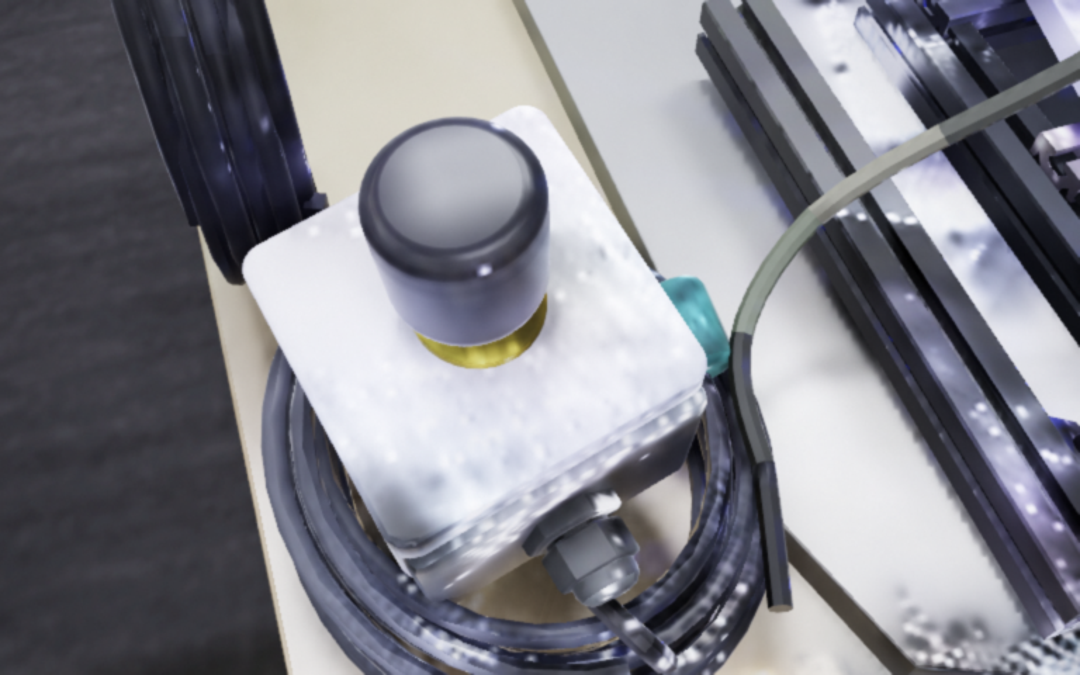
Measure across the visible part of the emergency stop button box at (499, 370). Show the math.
Actual size ~ 7.6 cm
Edges: (348, 472), (651, 270)
Size in the image = sqrt((651 - 348)**2 + (472 - 270)**2) = 364 px
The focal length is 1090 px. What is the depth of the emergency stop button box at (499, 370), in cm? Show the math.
Depth = focal length * actual size / size in the image = 1090 * 7.6 / 364 = 22.8 cm
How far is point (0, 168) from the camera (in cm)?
144.1
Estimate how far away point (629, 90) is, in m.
0.375
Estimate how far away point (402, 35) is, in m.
0.408
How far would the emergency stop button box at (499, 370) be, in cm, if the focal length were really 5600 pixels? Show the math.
Depth = focal length * actual size / size in the image = 5600 * 7.6 / 364 = 116.9 cm
